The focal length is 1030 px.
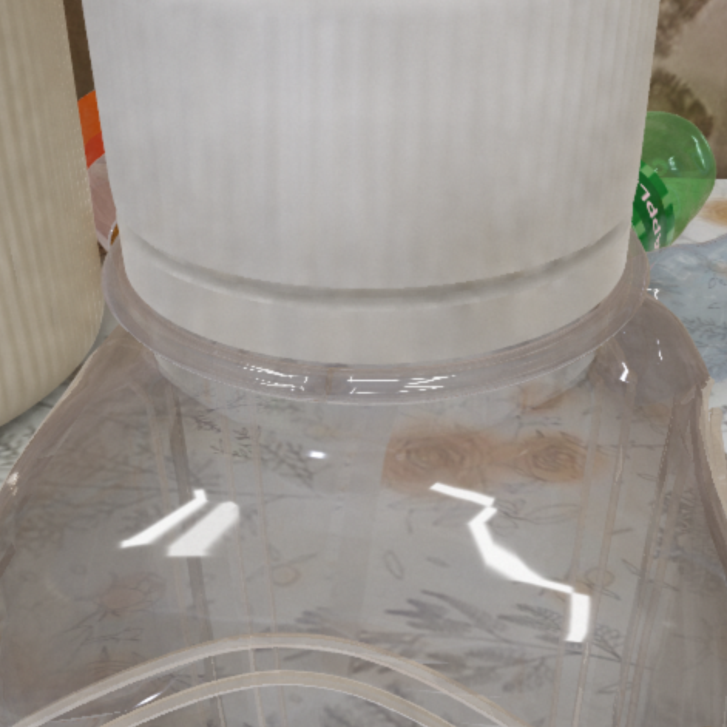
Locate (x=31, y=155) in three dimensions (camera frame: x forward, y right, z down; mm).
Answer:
(364, -115, -72)

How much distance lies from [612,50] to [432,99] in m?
0.011

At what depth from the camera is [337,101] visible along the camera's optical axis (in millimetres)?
51

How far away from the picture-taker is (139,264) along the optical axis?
64 millimetres

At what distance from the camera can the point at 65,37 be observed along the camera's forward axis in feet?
1.291

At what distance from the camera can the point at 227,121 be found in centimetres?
5.3

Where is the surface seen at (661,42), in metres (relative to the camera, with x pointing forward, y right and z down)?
(0.569, 0.164, -0.176)

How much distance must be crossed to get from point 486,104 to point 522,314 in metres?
0.013

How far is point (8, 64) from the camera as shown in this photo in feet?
1.132

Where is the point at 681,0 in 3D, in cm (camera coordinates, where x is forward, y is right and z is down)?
(55.7, 17.1, -19.4)

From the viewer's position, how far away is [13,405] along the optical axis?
38.7 cm

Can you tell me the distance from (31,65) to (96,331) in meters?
0.118

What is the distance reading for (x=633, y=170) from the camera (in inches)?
2.47

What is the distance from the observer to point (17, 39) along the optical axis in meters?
0.348

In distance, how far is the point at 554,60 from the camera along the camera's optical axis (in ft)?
0.172
